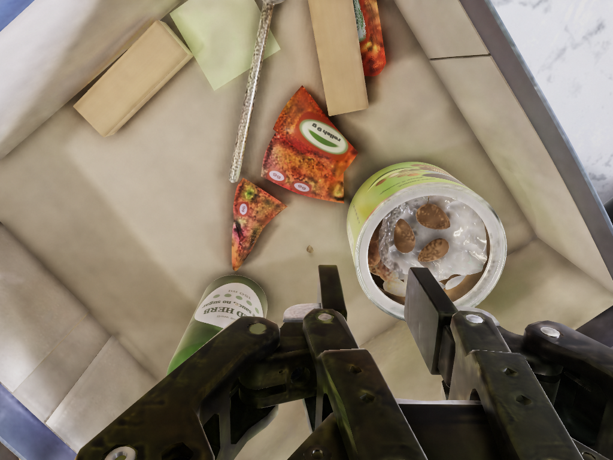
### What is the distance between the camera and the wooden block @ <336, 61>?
Roughly 27 centimeters

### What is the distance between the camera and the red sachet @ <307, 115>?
Roughly 29 centimeters

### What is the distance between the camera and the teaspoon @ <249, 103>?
Roughly 28 centimeters

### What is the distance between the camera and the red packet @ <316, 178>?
Roughly 30 centimeters

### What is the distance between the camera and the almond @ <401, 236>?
Roughly 28 centimeters

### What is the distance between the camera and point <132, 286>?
Roughly 34 centimeters

